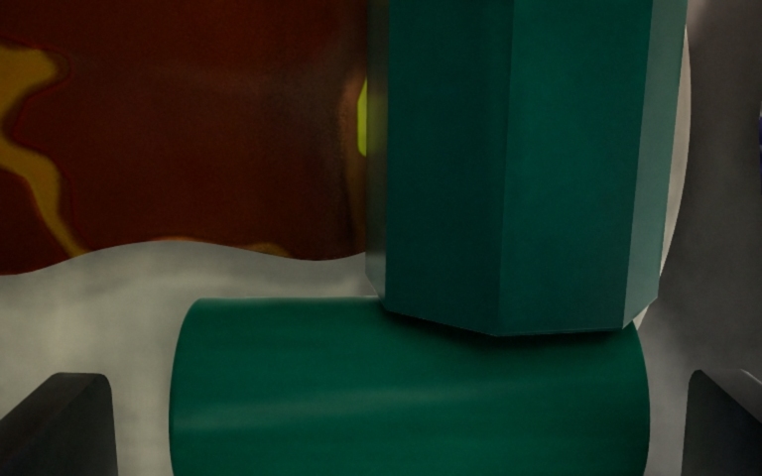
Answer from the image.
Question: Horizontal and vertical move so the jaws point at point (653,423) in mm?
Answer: right 51, down 18

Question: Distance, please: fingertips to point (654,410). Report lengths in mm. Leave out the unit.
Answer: 63

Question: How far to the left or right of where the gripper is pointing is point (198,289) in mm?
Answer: left 32

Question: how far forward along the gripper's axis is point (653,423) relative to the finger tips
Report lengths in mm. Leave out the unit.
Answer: 34

